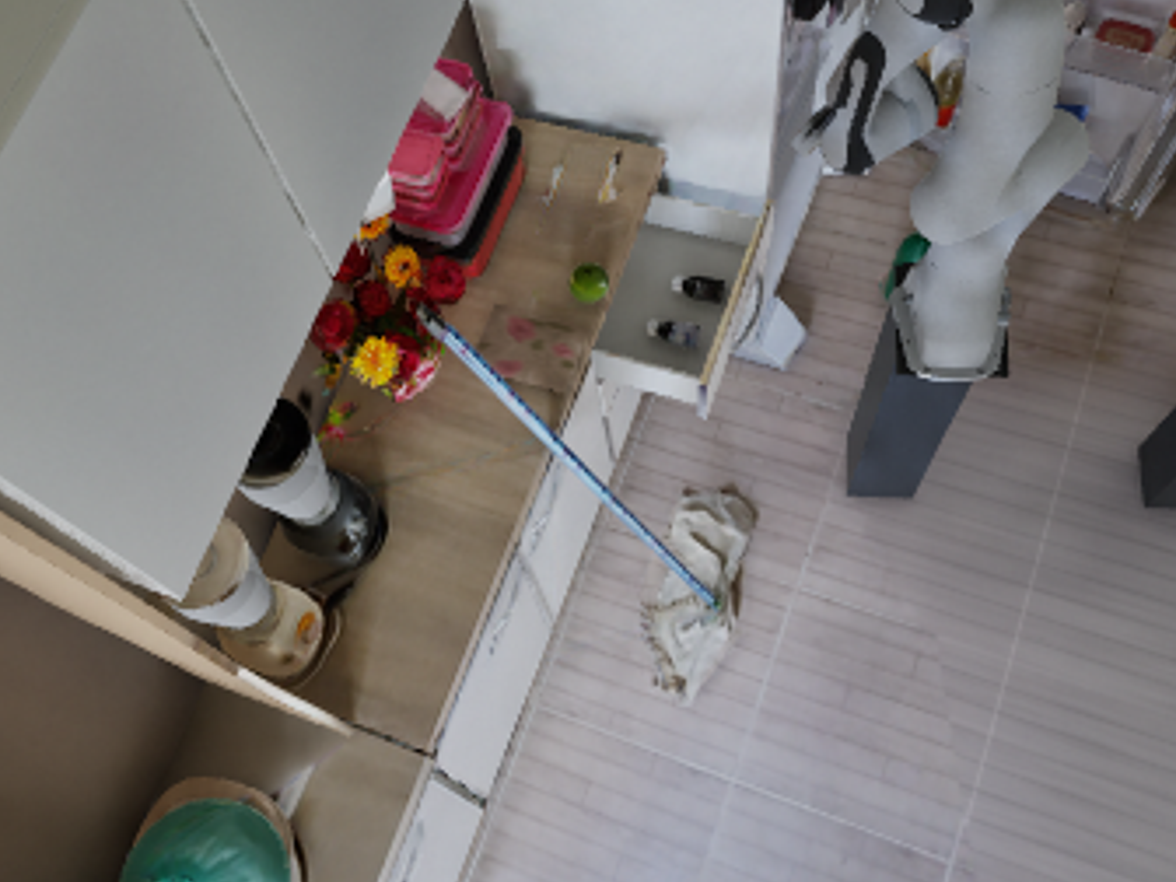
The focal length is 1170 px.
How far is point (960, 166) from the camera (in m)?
1.56
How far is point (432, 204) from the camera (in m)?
1.94
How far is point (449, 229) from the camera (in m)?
1.96
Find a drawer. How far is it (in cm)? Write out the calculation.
Position in the image: (656, 264)
Edge pixels: (652, 391), (724, 207)
Apparent span = sqrt((724 - 652)^2 + (391 - 207)^2) = 198 px
Actual span ≈ 38.0 cm
Distance = focal length * actual span / apparent span = 1170 * 38.0 / 198 = 224.5 cm
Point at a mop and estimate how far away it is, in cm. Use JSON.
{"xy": [691, 561], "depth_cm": 262.2}
